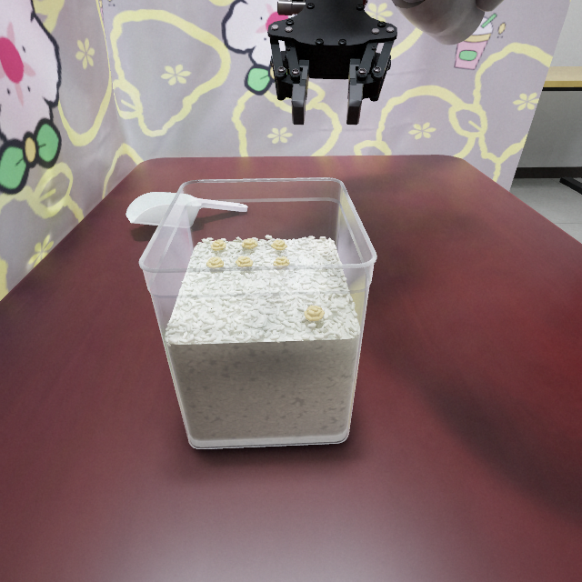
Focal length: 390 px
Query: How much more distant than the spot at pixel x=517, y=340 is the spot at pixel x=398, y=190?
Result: Just about 28.1 centimeters.
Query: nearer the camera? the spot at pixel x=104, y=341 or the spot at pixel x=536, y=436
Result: The spot at pixel x=536, y=436.
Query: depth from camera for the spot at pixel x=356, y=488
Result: 20.9 centimeters from the camera.
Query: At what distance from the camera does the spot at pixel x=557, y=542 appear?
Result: 18.7 centimeters.
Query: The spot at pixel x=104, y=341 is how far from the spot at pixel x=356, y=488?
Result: Straight line: 21.9 centimeters.
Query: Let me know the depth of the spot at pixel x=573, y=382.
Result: Somewhere near 27.1 centimeters.
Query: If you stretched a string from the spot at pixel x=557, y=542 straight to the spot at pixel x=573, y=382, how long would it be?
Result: Roughly 12.3 centimeters in a straight line.
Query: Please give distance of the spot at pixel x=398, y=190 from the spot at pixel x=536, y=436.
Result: Straight line: 42.7 centimeters.
